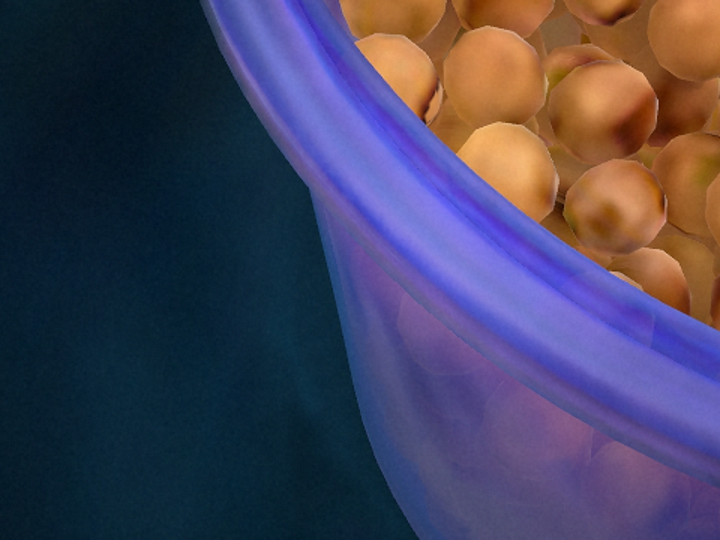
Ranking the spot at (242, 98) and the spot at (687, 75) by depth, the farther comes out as the spot at (242, 98).
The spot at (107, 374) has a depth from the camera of 48.2 centimetres.
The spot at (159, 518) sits 46.9 centimetres from the camera.
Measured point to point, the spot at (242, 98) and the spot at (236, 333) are 5.1 centimetres apart.
